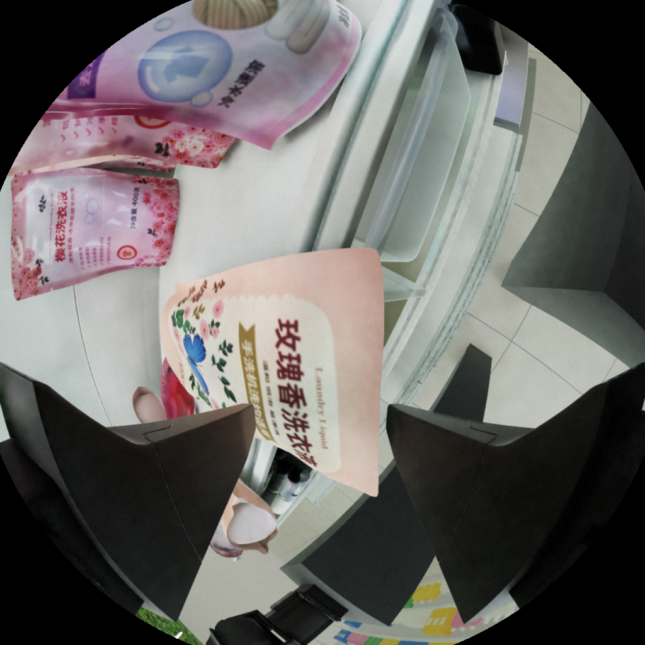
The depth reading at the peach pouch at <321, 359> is 3.1 in.
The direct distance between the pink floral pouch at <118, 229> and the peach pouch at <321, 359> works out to 10.1 in.
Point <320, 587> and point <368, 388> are 12.2 in apart.
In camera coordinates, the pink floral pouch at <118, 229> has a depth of 6.8 in.
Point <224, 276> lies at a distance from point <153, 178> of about 8.1 in.
